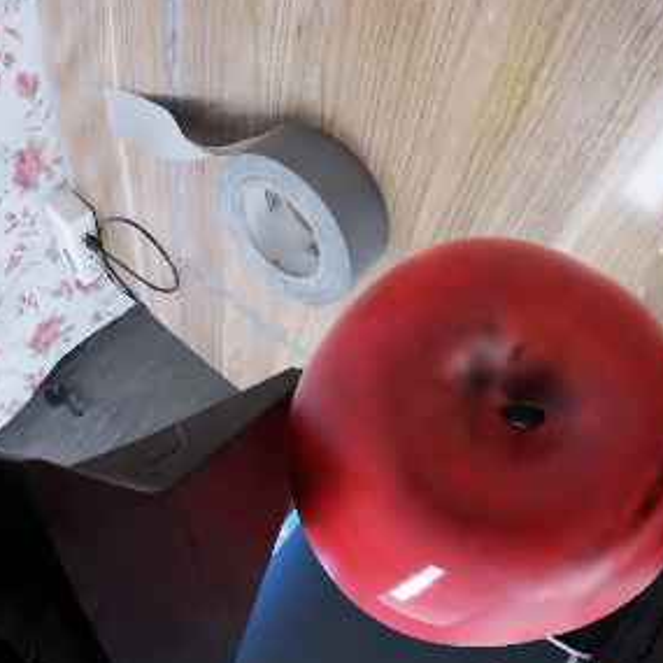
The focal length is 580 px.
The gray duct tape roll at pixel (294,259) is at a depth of 0.46 m.
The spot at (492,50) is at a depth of 0.27 m.
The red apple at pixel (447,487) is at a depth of 0.07 m.
